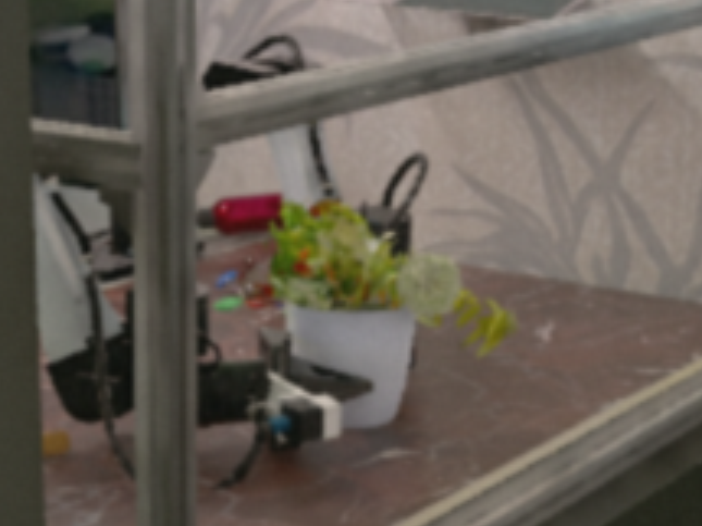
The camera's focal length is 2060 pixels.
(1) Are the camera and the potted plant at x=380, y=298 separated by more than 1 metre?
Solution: Yes
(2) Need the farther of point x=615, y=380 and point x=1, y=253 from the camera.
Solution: point x=615, y=380
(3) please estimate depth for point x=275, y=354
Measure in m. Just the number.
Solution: 1.83
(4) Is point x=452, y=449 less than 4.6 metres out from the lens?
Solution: Yes
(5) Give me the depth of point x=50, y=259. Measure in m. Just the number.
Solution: 1.85
